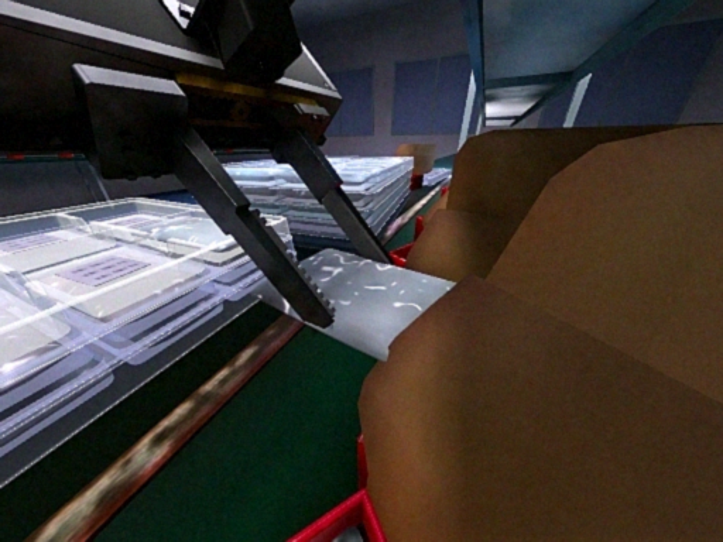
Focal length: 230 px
depth to the spot at (160,482) - 10.4cm.
depth to the small barcode card at (89,270) - 18.1cm.
distance camera to the clear plastic tray at (195,301) - 17.0cm.
